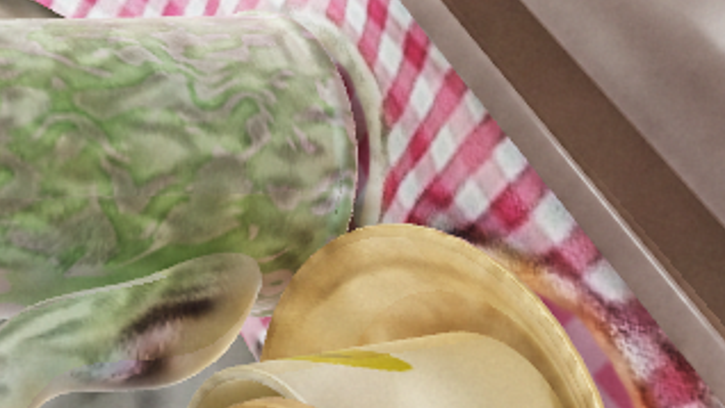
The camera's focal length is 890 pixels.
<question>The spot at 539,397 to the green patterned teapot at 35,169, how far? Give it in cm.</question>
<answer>16.5 cm</answer>
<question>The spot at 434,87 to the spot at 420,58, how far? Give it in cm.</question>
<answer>1.2 cm</answer>
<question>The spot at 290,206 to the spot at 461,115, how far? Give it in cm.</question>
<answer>6.7 cm</answer>
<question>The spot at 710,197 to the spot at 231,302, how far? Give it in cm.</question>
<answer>14.9 cm</answer>
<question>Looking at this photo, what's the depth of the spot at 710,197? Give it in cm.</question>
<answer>24.7 cm</answer>
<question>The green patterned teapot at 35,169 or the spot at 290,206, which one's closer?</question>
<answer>The green patterned teapot at 35,169</answer>
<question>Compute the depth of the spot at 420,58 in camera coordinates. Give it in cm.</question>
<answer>32.0 cm</answer>
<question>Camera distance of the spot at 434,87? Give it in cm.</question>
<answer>31.6 cm</answer>
